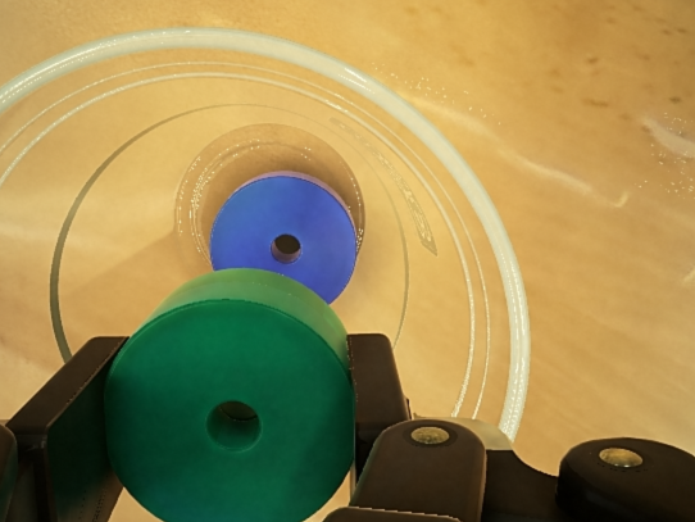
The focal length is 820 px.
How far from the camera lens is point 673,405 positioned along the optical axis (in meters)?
0.238

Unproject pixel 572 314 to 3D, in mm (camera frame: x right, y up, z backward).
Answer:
(63, -15, -231)

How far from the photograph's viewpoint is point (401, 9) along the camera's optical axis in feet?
0.692

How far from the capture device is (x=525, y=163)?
0.221 meters

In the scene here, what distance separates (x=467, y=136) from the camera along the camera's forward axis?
21.9cm

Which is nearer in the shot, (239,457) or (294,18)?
(239,457)

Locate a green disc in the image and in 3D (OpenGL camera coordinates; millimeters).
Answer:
(181, 455), at (-24, -28, -117)

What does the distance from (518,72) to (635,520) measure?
159 millimetres

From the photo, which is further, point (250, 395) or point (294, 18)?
point (294, 18)

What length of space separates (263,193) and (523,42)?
7.8 cm

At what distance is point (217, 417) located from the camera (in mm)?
123

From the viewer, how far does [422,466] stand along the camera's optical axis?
0.081m

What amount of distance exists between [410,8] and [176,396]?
0.438 feet

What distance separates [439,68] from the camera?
0.704ft

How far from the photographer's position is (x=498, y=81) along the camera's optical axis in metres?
0.215

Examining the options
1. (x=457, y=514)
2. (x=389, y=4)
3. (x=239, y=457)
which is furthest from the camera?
(x=389, y=4)

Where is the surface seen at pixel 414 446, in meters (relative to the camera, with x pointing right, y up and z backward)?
(0.007, -0.019, -0.085)

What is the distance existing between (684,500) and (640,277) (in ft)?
0.534
